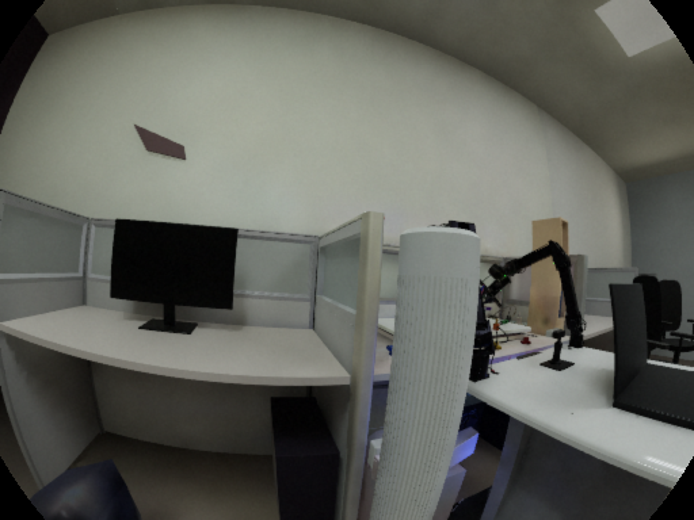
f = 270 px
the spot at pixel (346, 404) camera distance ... 0.74 m.
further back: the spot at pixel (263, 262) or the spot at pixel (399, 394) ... The spot at pixel (263, 262).
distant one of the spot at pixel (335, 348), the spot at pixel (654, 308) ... The spot at pixel (654, 308).
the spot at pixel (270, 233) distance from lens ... 1.22 m.
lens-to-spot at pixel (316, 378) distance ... 0.66 m.
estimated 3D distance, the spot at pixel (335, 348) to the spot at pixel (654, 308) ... 2.33 m.
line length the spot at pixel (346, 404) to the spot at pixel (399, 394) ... 0.38 m.
